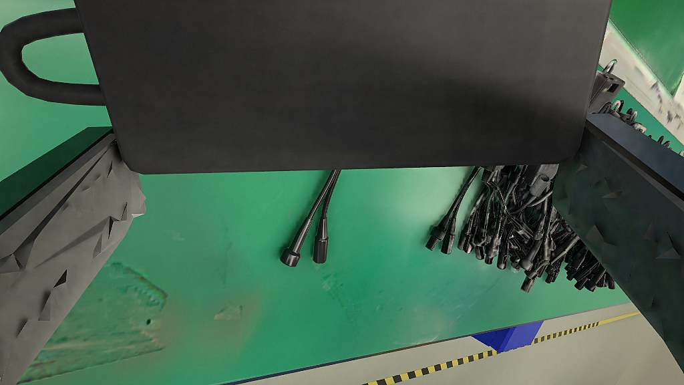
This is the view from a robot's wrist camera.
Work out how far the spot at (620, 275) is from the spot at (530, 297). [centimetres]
75.7 centimeters
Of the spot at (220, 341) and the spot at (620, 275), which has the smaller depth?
the spot at (620, 275)
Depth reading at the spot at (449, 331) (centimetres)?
60.8 centimeters
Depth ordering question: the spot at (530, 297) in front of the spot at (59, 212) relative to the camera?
no
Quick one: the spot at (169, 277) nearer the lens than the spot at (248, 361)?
yes
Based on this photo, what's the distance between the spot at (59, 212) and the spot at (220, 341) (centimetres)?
32.7 centimeters
